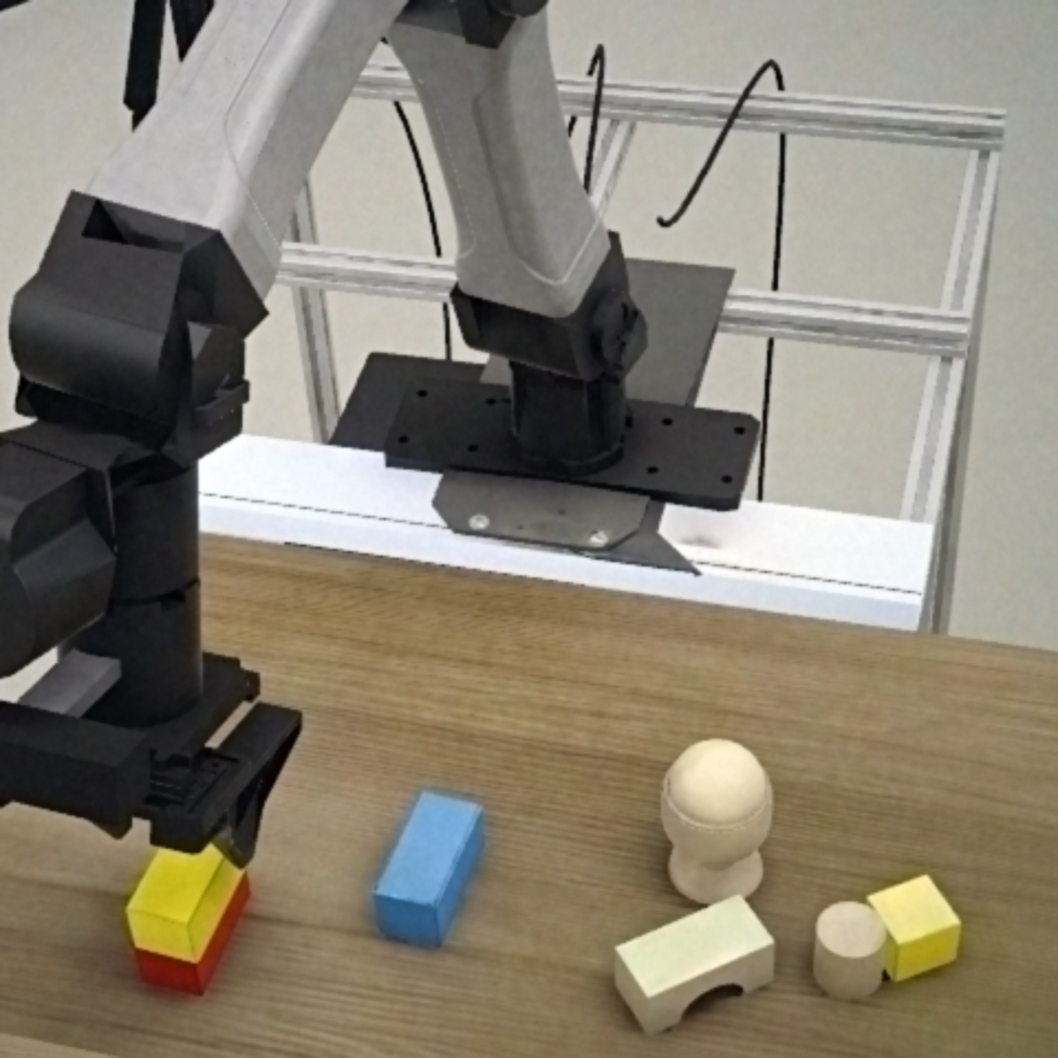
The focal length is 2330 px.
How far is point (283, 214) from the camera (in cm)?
87.9
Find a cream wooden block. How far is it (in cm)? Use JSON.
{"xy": [662, 962], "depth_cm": 98.6}
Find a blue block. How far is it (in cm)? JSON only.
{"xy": [424, 880], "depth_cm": 102.7}
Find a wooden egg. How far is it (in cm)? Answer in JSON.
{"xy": [724, 770], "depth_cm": 99.7}
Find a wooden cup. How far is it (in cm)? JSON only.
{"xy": [702, 871], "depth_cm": 104.1}
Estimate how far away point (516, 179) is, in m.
1.071
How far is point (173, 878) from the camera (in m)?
1.006
